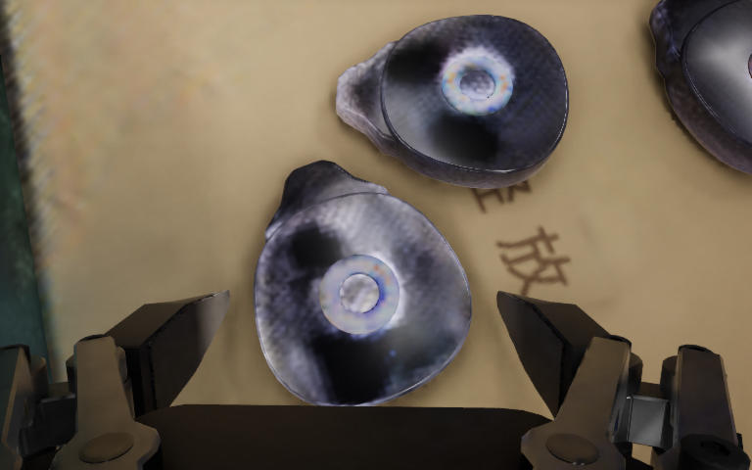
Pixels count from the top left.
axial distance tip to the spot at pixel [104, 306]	0.6 cm
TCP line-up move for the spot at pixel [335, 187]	1.0 cm left; 3.4 cm up
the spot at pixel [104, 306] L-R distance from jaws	9.1 cm left
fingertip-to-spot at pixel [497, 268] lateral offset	4.8 cm right
